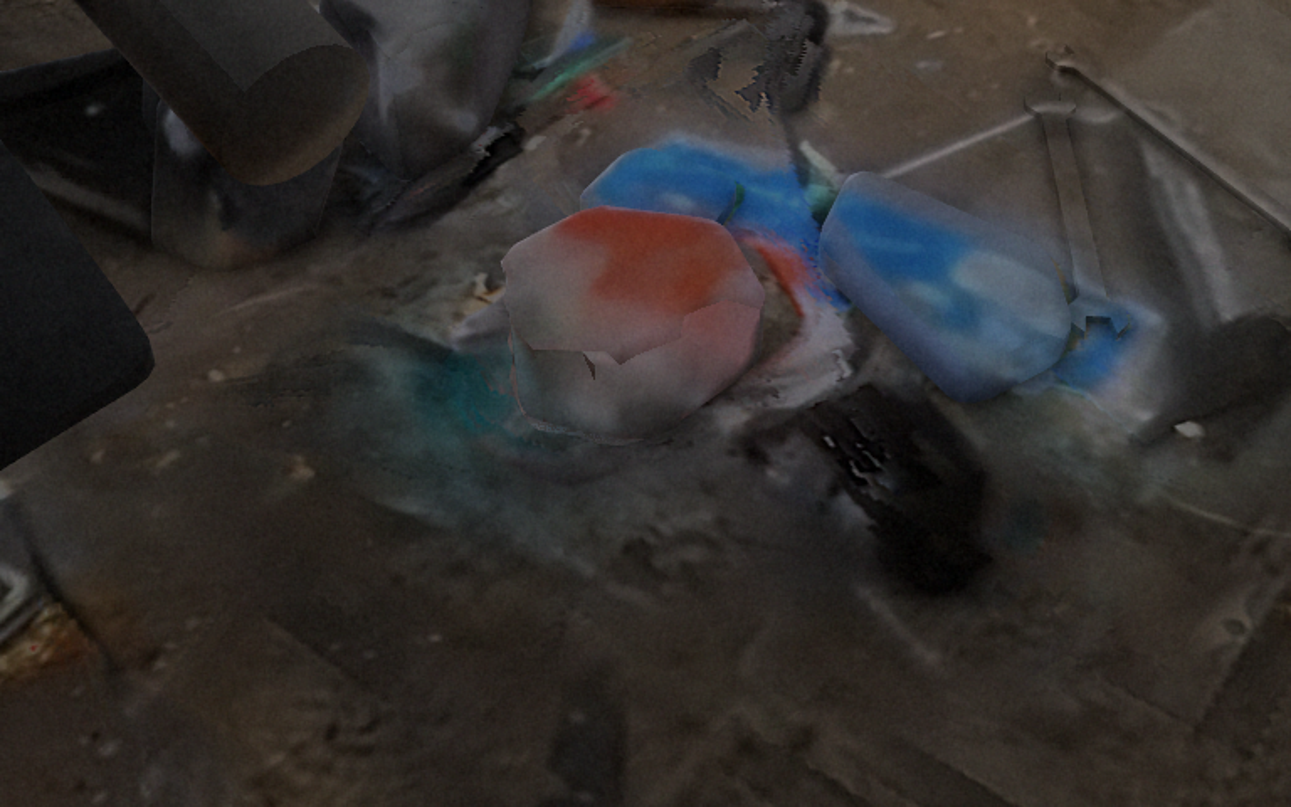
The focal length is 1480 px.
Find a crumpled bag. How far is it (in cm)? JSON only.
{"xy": [619, 348], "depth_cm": 58.2}
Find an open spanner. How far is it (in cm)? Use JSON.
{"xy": [1117, 318], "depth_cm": 66.4}
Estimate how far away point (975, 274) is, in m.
0.661
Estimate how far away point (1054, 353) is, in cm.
64.2
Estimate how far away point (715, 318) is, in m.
0.608
